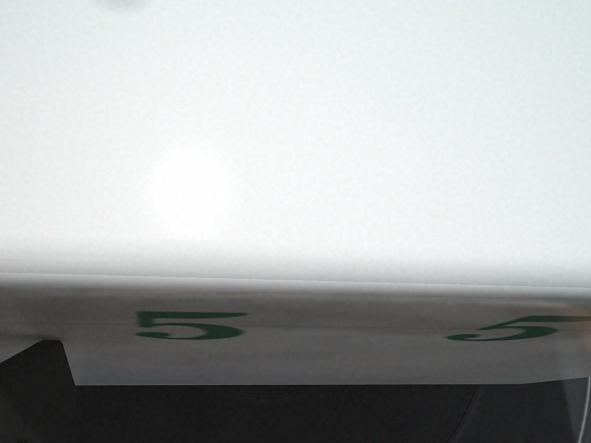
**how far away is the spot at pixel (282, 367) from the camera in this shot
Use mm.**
133 millimetres

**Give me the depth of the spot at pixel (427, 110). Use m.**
0.062 metres

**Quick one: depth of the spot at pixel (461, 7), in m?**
0.069 metres

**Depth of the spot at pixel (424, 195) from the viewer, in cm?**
5.7 centimetres

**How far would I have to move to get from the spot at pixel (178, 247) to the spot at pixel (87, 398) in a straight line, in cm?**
21.7 centimetres

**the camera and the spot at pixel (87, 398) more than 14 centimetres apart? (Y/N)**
Y

